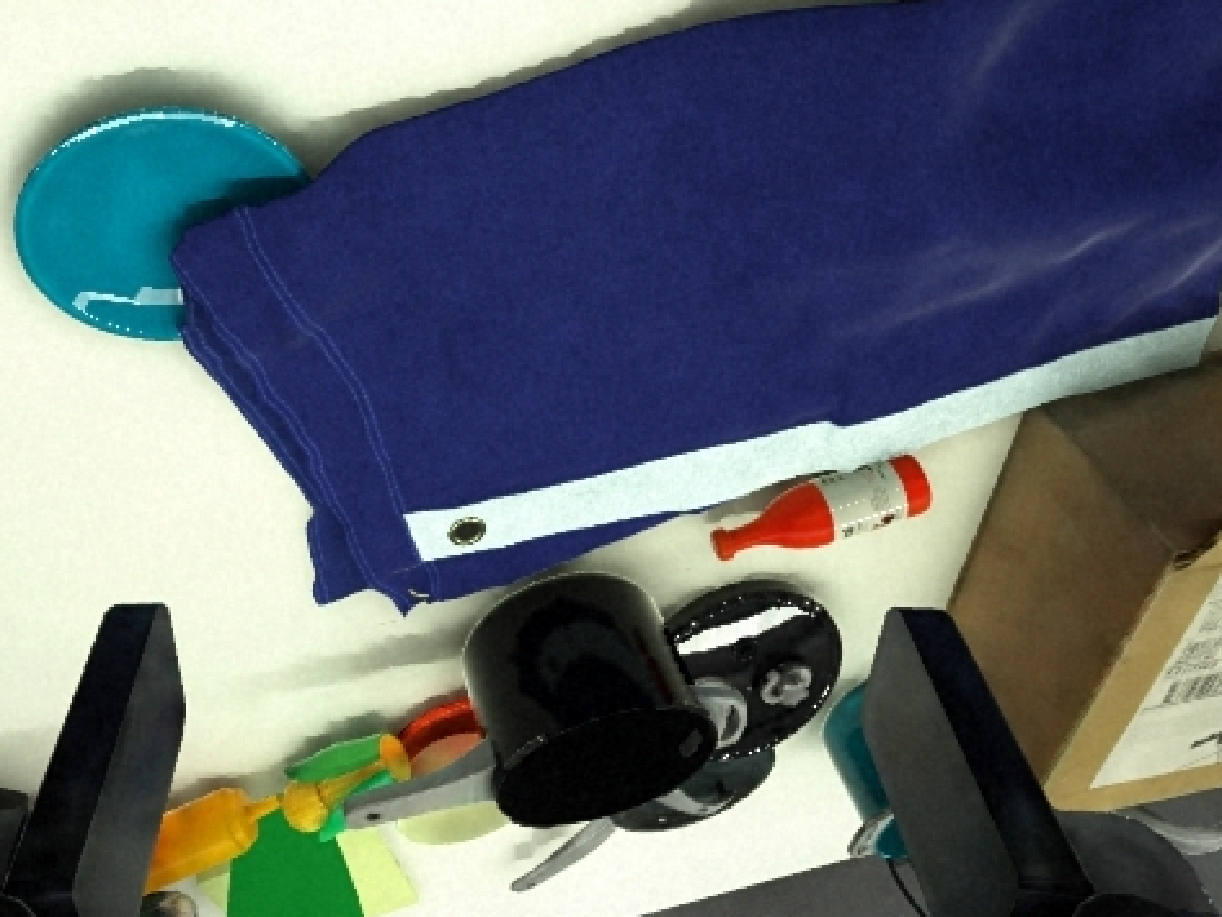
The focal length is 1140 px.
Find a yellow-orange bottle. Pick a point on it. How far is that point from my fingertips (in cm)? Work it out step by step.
Where the fingertips would meet: pixel (520, 581), depth ≈ 15.2 cm
Yellow-orange bottle: pixel (197, 851), depth ≈ 60.8 cm
Forward = object depth - fingertip depth = 60.8 - 15.2 = 45.6 cm
Right of the fingertips ≈ -14.8 cm
Down from the fingertips ≈ 23.9 cm
Total distance = √(forward² + right² + down²) = √(45.6² + (-14.8)² + 23.9²) = 53.6 cm
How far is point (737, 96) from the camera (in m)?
0.393
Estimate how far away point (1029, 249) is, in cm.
45.8
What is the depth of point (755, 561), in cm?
62.2
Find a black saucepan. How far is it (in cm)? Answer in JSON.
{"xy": [595, 747], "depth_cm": 61.9}
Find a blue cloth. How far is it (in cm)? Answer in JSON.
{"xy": [406, 295], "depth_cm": 42.7}
